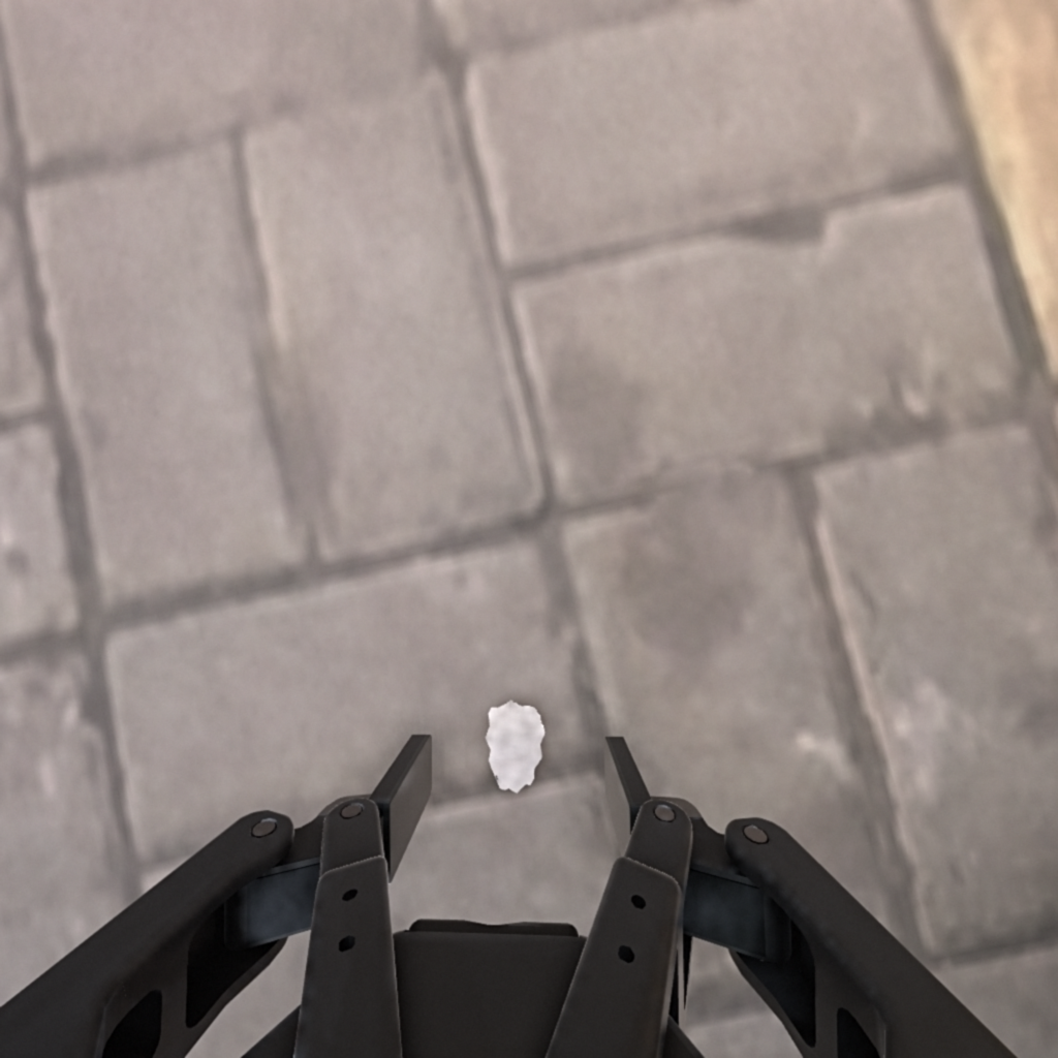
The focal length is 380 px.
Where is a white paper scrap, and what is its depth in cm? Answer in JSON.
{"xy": [506, 760], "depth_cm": 15.0}
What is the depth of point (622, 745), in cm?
12.7
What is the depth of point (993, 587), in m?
0.149
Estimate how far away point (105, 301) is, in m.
0.165
